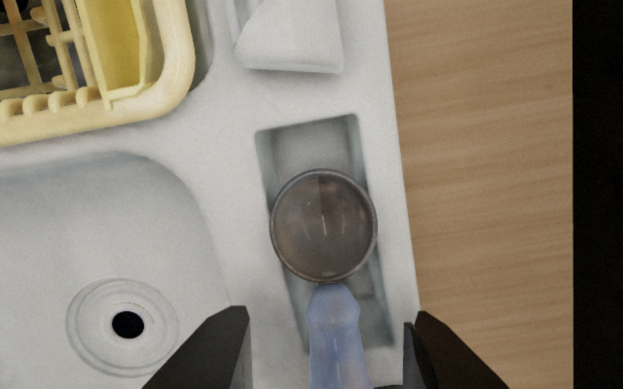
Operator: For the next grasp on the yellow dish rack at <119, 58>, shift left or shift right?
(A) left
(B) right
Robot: (A) left
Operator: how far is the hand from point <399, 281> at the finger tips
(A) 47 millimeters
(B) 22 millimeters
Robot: (A) 47 millimeters
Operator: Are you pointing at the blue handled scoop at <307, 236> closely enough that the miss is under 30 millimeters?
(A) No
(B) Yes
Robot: (B) Yes
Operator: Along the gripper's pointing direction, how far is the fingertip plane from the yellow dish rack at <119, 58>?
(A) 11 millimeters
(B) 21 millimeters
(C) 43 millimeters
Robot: (C) 43 millimeters
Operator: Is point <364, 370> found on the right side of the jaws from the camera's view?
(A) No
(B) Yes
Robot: (B) Yes
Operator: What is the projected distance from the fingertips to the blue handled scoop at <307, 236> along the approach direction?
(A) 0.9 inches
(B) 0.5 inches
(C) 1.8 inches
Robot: (C) 1.8 inches
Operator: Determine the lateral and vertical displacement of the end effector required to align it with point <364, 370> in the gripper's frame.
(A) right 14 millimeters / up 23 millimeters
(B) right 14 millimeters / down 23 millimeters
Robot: (B) right 14 millimeters / down 23 millimeters
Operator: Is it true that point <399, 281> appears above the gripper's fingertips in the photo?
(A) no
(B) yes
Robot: (B) yes
